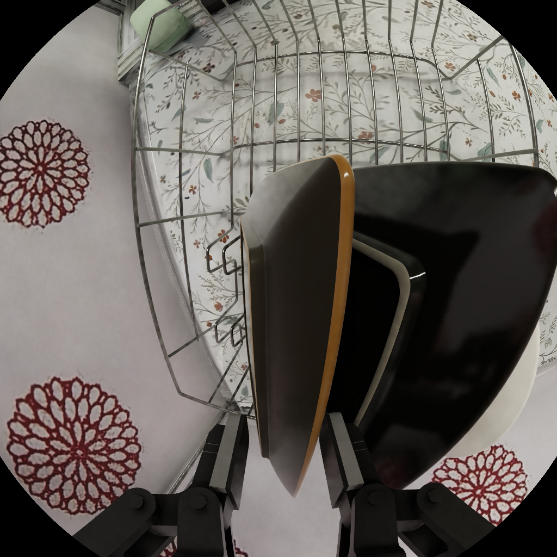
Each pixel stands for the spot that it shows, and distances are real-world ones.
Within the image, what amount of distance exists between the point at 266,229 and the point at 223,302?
0.262 metres

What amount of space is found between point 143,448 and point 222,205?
384 millimetres

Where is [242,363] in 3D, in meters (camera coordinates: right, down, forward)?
(-0.058, 0.139, 0.352)

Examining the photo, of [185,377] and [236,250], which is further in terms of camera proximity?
[185,377]

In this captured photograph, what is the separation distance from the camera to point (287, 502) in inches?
8.76

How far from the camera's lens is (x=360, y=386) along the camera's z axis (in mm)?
92

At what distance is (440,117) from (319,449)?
0.506 metres

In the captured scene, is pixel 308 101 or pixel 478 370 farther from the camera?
pixel 308 101

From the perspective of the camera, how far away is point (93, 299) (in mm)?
240

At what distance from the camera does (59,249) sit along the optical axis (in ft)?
0.641

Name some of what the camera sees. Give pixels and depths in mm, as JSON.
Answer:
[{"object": "metal wire dish rack", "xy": [164, 352], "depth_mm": 218}]

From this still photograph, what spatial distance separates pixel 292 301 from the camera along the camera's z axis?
6.1 centimetres

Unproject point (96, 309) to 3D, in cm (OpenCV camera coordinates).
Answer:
(-25.1, 4.3, 24.2)

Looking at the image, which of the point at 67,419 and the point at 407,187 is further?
the point at 67,419

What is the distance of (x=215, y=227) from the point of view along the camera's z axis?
285 mm

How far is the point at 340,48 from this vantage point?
16.1 centimetres

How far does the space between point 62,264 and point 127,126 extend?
0.931ft

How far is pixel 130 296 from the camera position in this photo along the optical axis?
30.0 centimetres
